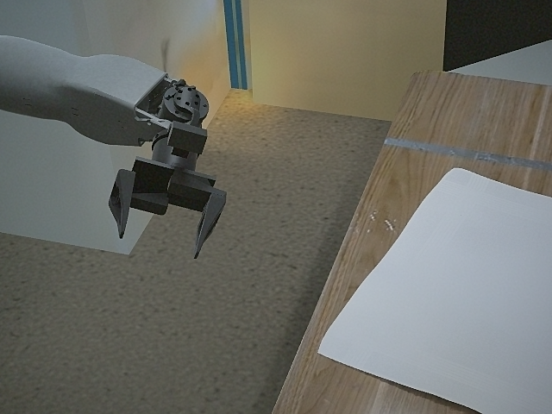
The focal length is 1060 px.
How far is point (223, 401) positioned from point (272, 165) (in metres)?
0.88

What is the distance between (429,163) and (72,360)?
1225 mm

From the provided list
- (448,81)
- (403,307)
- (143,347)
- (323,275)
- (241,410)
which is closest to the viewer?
(403,307)

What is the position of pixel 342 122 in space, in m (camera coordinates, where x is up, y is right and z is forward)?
(0.252, 0.200, 3.181)

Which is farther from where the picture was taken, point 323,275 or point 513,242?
point 323,275

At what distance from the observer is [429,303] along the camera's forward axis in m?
1.34

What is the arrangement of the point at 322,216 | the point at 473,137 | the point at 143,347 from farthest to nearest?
the point at 322,216, the point at 143,347, the point at 473,137

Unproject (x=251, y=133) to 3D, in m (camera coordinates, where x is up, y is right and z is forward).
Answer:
(0.219, -0.073, 3.163)

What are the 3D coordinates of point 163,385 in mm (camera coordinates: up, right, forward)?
(-404, -255, 2410)

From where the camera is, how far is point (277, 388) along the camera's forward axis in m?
2.38

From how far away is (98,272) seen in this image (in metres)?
2.71

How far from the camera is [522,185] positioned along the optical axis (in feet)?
4.98

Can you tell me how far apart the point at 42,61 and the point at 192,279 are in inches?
51.20

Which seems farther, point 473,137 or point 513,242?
point 473,137

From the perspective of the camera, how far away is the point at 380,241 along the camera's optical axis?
1441mm

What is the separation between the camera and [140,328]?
2554 mm

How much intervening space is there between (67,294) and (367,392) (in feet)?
5.10

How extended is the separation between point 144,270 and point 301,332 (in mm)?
462

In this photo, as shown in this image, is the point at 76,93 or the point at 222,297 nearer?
the point at 76,93

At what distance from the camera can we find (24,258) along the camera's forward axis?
9.097 feet

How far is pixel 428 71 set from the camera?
1.77 meters

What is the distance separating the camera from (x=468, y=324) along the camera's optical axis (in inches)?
51.58

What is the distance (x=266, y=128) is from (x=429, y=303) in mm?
1884
